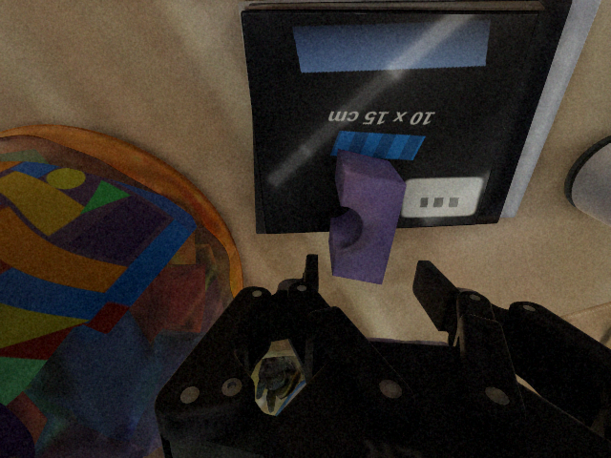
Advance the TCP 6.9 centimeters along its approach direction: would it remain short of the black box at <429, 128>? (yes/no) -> No.
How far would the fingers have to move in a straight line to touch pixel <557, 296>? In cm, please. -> 27.6
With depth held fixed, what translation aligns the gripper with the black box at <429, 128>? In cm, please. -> 4.0 to the right; 8.0 up
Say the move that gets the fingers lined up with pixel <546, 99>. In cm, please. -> 12.5 to the right; 9.9 up
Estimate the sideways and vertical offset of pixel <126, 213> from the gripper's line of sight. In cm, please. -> 16.0 to the left; 2.6 up
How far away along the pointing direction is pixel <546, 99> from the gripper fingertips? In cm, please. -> 5.7
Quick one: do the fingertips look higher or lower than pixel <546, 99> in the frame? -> Lower.
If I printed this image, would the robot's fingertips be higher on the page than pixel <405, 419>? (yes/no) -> Yes.
